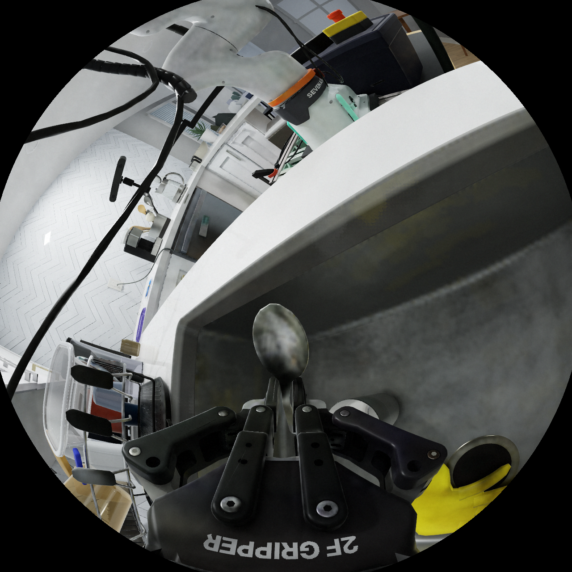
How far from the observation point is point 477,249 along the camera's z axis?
148mm

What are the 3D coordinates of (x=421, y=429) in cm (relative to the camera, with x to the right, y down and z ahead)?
(17.7, 18.7, 18.0)

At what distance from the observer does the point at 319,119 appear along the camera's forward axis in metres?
0.29

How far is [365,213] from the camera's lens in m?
0.12

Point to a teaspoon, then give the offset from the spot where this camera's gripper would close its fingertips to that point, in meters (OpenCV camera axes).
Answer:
(274, 350), offset (-0.006, -0.033, -0.013)

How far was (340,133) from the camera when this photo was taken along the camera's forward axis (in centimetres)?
13.4

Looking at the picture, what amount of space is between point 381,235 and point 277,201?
91 mm

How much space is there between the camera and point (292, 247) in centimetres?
14.4

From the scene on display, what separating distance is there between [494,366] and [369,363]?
0.18m

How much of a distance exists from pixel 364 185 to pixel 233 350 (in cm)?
32.4

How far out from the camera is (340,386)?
11.52 inches

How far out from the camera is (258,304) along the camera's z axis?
233mm

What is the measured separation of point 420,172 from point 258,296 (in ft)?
0.58

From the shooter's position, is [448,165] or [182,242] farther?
[182,242]

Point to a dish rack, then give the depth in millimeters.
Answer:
(105,379), 158 millimeters

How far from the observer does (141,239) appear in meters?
1.24

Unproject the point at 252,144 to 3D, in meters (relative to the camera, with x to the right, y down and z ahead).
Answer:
(-0.250, -1.067, 1.278)

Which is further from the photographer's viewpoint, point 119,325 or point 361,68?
point 119,325

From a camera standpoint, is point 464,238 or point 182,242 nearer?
point 464,238
